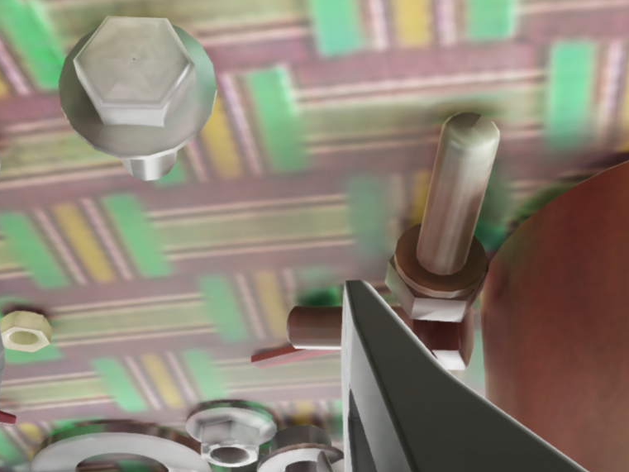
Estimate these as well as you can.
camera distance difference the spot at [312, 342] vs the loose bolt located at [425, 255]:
31 mm
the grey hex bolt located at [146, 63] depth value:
143 mm
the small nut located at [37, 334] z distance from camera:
229 mm
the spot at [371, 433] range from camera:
96 mm
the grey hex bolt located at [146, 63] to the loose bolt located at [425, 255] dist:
75 mm
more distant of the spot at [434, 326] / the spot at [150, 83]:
the spot at [434, 326]
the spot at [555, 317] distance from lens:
176 mm
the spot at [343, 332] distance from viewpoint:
127 mm
